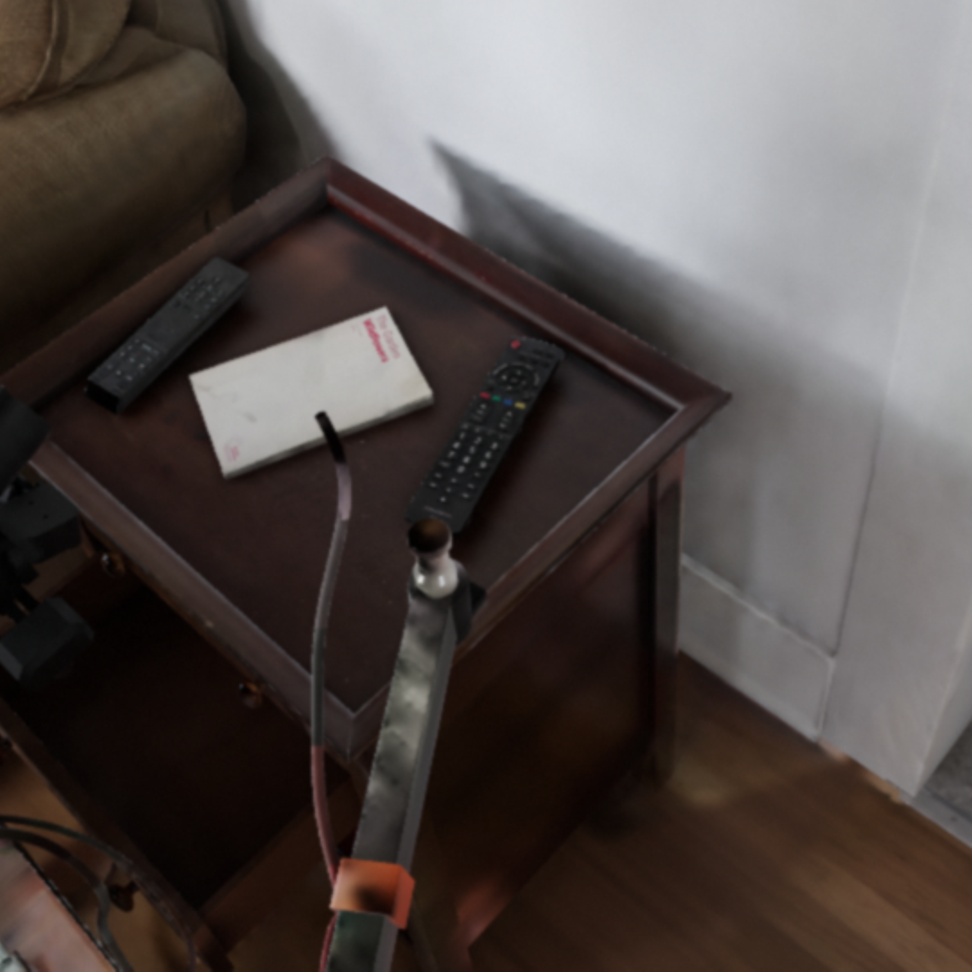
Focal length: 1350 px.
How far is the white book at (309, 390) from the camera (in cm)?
117.0
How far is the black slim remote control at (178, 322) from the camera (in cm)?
124.7
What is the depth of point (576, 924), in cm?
150.6
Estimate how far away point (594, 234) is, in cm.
131.0
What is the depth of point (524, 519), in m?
1.073
